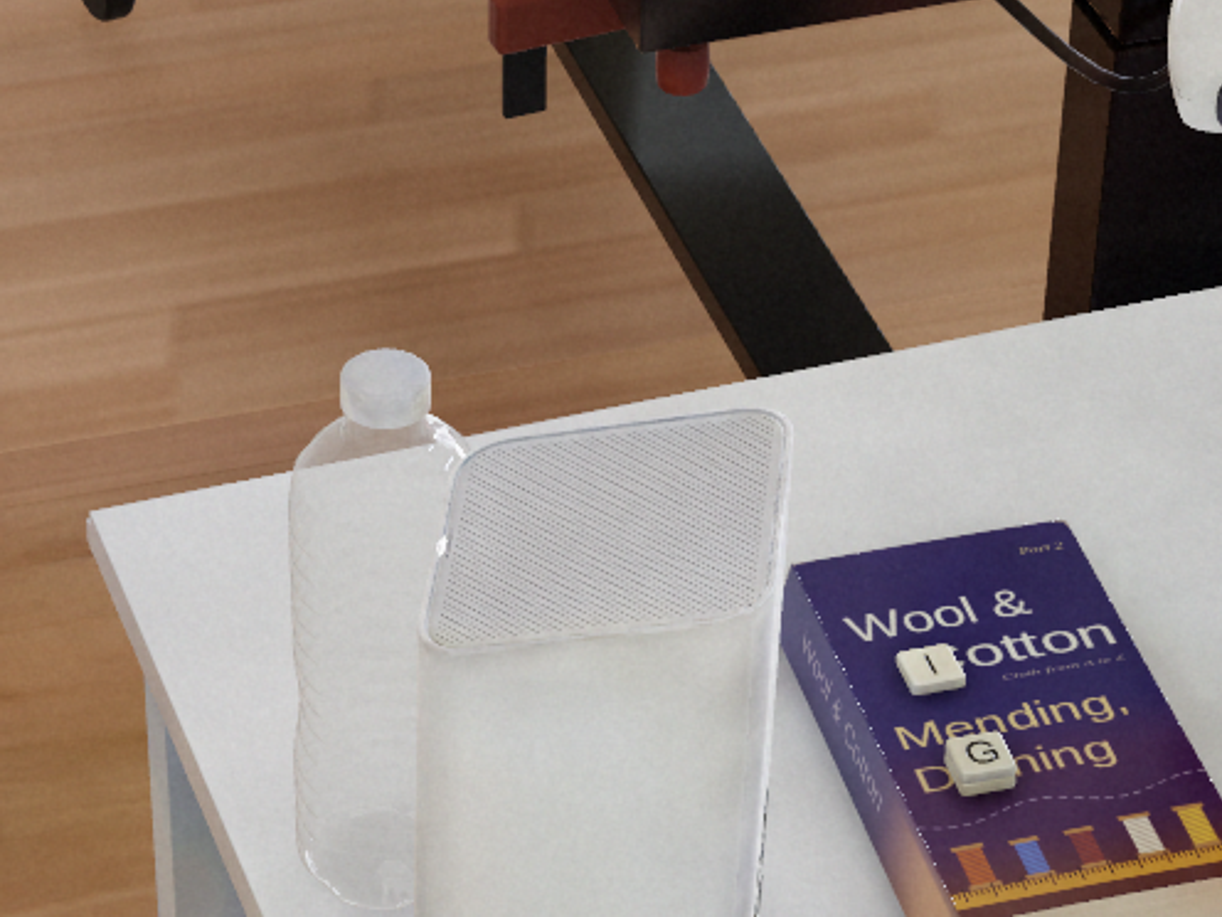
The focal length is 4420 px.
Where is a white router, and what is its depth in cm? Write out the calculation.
Location: (590, 610)
Endpoints: (416, 659), (775, 664)
Size in the image = √((775 − 416)² + (664 − 659)²) = 359 px
Physical size ≈ 10.2 cm
Distance = focal length × physical size / size in the image = 4420 × 10.2 / 359 = 125.6 cm
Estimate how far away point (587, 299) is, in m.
2.800
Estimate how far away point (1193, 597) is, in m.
1.594
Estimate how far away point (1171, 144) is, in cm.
197.4
